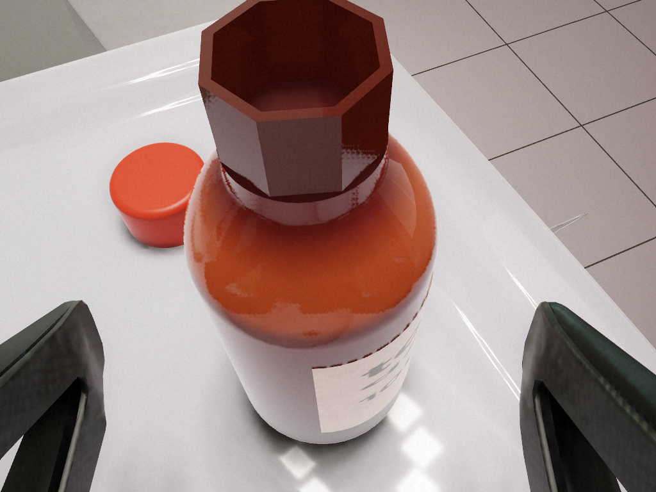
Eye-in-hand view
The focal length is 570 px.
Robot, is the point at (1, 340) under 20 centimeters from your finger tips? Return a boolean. True
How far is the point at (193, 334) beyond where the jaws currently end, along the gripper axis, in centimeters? 4.2 centimeters
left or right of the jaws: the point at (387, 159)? Right
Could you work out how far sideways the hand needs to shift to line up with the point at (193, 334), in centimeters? Left by 3.4 centimeters
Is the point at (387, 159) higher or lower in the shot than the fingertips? Higher
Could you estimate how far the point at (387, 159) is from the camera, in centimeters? 7.9 centimeters
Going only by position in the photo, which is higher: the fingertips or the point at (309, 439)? The fingertips
